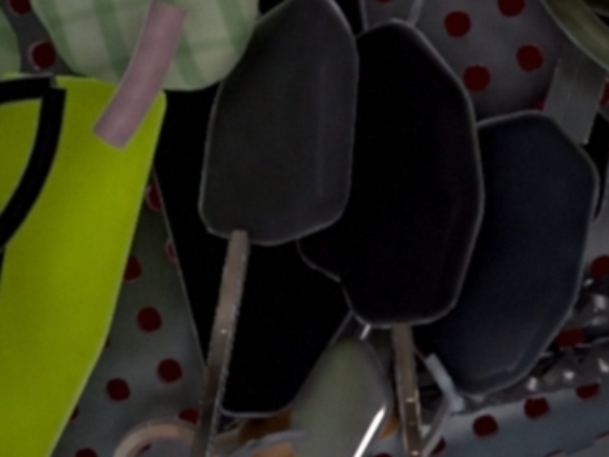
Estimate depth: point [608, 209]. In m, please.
0.147 metres
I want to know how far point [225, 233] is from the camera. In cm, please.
12.8 centimetres
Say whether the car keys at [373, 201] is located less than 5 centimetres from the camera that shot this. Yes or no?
no
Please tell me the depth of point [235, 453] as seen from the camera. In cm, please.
14.0 centimetres
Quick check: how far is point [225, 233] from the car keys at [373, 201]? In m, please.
0.021 metres
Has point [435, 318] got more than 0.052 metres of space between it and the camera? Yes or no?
yes
